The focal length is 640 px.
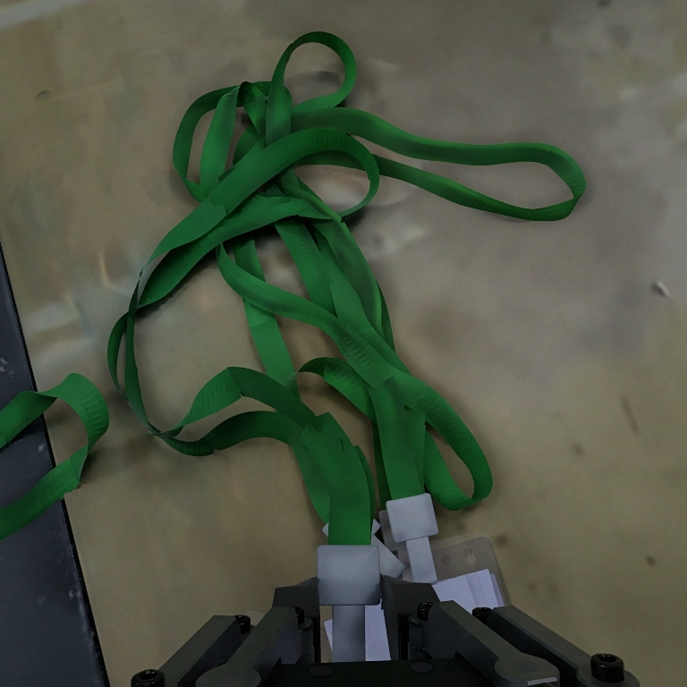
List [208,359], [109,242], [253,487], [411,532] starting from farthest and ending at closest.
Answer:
[109,242]
[208,359]
[253,487]
[411,532]

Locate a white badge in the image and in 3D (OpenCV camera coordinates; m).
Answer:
[409, 525], at (0.030, 0.084, 0.296)

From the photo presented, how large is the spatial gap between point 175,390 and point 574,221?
23.5 centimetres

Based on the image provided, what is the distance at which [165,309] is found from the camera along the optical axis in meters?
0.346

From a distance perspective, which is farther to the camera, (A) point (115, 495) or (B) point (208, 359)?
(B) point (208, 359)

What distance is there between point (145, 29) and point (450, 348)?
27.8cm

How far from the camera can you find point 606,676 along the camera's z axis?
0.107 m

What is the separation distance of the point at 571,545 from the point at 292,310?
0.178 m

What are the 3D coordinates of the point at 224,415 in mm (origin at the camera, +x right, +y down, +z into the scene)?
(-61, 37, 328)

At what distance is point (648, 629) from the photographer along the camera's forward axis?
294mm

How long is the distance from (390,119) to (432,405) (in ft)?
0.577

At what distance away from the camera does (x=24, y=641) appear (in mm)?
297

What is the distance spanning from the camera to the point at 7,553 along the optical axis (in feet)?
1.015

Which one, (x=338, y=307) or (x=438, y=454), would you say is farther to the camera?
(x=338, y=307)

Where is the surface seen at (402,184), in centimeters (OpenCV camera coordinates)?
(3.4, -9.1, 36.7)

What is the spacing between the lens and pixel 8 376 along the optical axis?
337 mm

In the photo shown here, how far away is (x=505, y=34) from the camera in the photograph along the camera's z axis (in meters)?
0.398

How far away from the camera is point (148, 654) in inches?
11.61
